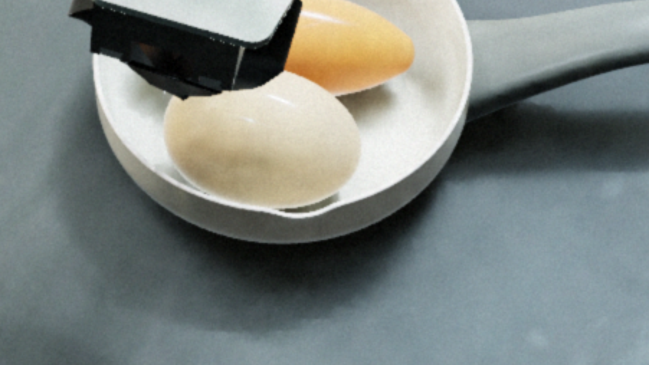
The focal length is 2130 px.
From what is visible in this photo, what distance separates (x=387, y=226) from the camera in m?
0.655

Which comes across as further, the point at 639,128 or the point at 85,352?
the point at 639,128

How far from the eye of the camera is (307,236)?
629 millimetres

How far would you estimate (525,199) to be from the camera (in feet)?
2.171

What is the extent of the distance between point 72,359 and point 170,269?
4.2 centimetres

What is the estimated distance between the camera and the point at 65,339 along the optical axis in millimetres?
630

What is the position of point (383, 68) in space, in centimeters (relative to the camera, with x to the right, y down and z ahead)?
(1.8, -3.6, 66.2)

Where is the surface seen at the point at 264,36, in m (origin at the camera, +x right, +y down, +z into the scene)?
(-0.013, -0.032, 0.467)

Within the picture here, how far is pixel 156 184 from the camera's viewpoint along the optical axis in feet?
2.066

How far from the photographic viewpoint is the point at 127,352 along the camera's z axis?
2.059ft

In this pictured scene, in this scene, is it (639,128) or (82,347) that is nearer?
(82,347)

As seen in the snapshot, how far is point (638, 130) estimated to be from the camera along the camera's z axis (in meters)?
0.678

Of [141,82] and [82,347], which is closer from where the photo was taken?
[82,347]

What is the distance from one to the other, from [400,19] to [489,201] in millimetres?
71

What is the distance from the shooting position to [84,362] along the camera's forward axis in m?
0.625

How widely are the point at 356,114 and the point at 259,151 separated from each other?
61 millimetres

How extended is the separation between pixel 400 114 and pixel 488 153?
31 mm

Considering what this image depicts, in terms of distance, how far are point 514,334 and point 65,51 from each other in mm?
176

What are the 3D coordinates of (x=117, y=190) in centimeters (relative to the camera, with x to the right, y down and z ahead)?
(-6.4, 0.2, 66.1)

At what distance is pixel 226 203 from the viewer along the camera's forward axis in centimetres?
61.9

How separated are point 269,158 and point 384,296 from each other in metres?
0.056
